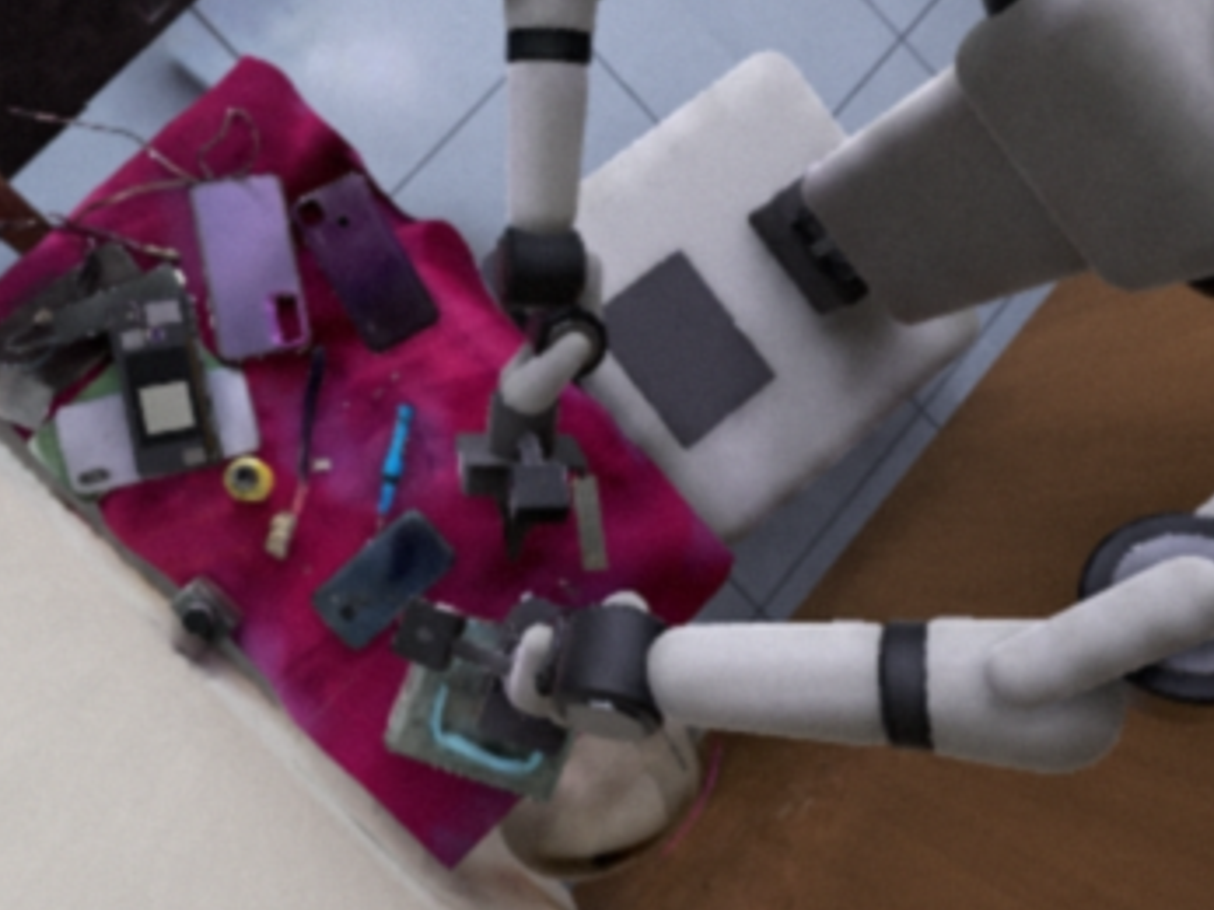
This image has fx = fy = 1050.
1. Give me the longest visible dimension of the purple back cover at column 376, row 267. (in mm) Tell me briefly.
It comes to about 156 mm.
2. If you measured the lavender phone at column 239, row 316 with a tape, what would you get along its longest side (mm)? Tell me briefly.
Maybe 162 mm.
3. How far should the jaws open to grab the purple back cover at column 376, row 267 (mm)? Tell me briefly.
I'd estimate 75 mm.
4. Any idea how far the purple back cover at column 376, row 267 is from the lavender phone at column 239, row 316 (mm)? Tell me briefly.
It comes to 129 mm.
5. the lavender phone at column 239, row 316 how wide
(in mm) Tell me briefly.
It measures about 83 mm.
